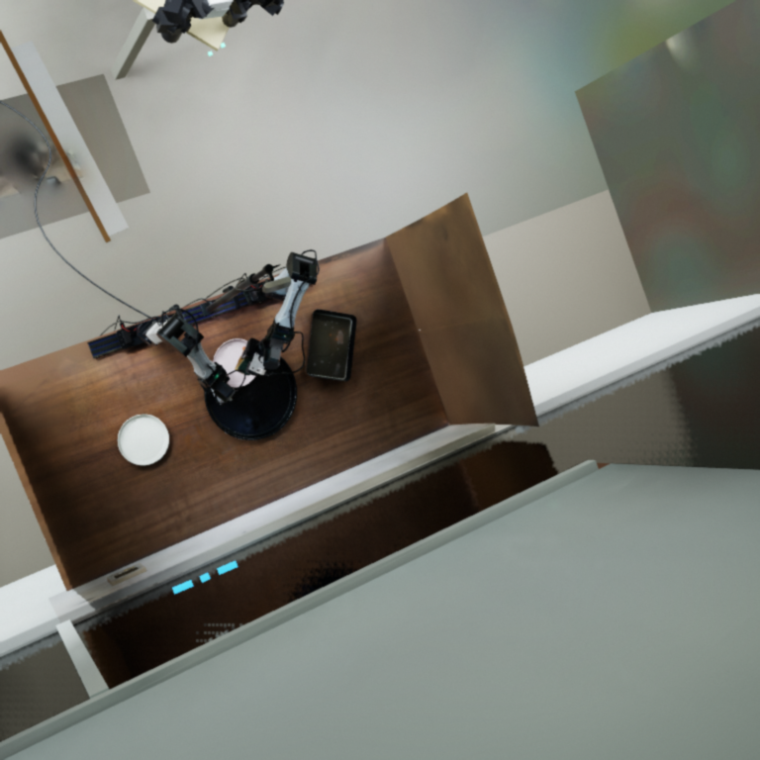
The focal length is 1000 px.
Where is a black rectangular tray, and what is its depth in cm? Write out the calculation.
Pixel: (328, 345)
Endpoints: (327, 378), (334, 311)
Size in pixels = √((334 - 327)² + (378 - 311)²) = 67 px
Physical size ≈ 26.6 cm
Distance from the camera = focal length · physical size / size in pixels = 1000 · 26.6 / 67 = 397.0 cm
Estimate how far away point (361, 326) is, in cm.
399.3
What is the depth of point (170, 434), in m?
3.680
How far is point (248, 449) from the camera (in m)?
3.790
